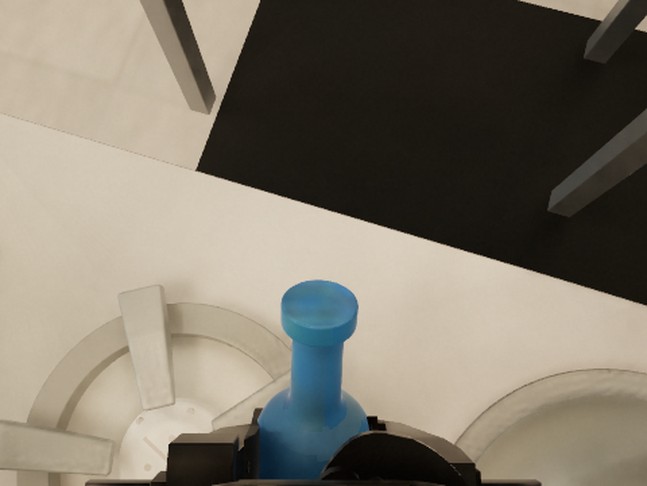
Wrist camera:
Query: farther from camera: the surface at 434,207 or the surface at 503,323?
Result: The surface at 434,207 is more distant.
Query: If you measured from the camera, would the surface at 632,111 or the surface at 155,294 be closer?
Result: The surface at 155,294 is closer.
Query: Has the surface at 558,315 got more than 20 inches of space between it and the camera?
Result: No
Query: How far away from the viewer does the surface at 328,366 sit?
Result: That's 5.3 inches.
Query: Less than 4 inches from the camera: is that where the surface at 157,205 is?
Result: No
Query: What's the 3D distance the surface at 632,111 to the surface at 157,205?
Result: Roughly 29.8 inches in a straight line.
